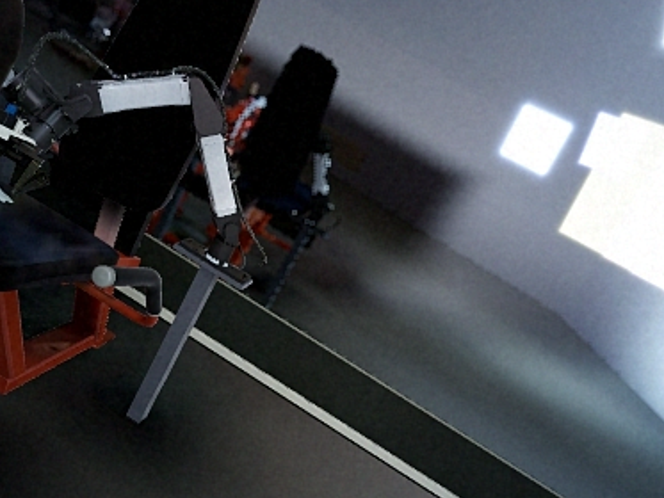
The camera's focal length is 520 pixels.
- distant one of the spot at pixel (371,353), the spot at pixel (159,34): The spot at pixel (371,353)
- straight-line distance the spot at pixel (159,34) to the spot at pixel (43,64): 1.03 m
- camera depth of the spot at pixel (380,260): 1.88 m
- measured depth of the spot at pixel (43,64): 2.01 m
